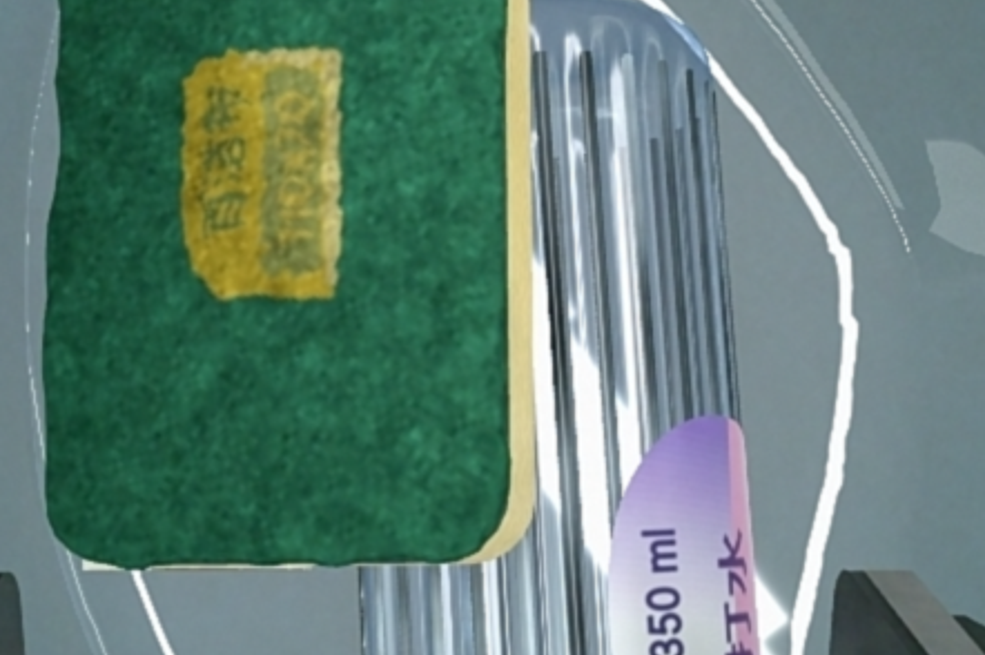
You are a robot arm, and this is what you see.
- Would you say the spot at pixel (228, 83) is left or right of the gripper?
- Left
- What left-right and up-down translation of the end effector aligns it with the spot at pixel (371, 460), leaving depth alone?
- 0.8 centimetres left, then 0.8 centimetres up
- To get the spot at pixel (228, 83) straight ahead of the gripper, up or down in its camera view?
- Up
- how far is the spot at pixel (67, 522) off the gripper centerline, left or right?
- 5.1 centimetres left
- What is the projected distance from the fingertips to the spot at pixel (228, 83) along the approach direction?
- 6.4 centimetres
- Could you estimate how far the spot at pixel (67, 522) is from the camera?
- 19.6 centimetres
